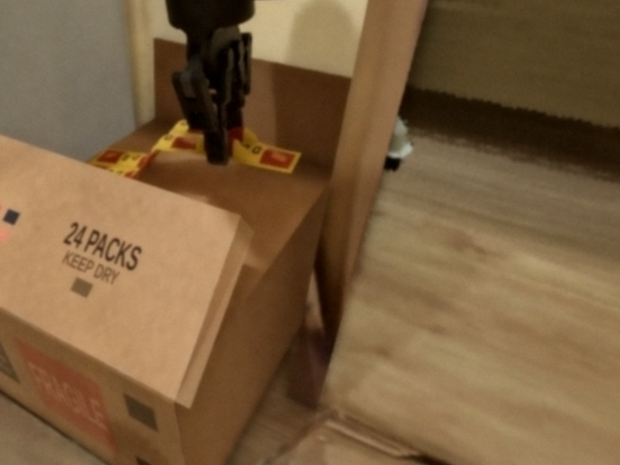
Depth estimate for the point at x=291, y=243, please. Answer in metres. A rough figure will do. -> 0.50
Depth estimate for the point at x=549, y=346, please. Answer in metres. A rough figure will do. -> 0.40
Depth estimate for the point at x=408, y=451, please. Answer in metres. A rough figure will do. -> 0.52
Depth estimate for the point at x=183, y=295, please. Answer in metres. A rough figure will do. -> 0.34
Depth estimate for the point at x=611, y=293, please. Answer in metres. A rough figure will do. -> 0.37
